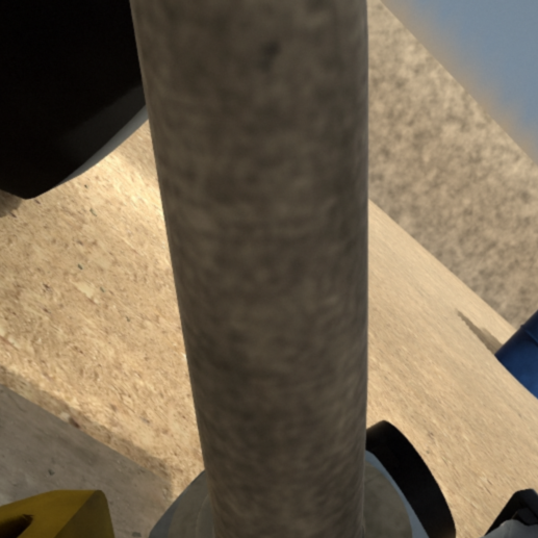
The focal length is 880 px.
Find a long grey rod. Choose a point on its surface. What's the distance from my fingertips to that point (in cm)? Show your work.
Where the fingertips would meet: pixel (339, 529), depth ≈ 9.8 cm
Long grey rod: pixel (297, 167), depth ≈ 5.5 cm
Ahead = object depth − fingertip depth = 5.5 − 9.8 = -4.3 cm
Right of the fingertips ≈ -0.3 cm
Down from the fingertips ≈ -3.4 cm
Distance = √(ahead² + right² + down²) = √((-4.3)² + (-0.3)² + (-3.4)²) = 5.5 cm
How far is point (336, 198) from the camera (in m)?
0.058
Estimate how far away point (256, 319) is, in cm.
6.2
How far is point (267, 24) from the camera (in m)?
0.050
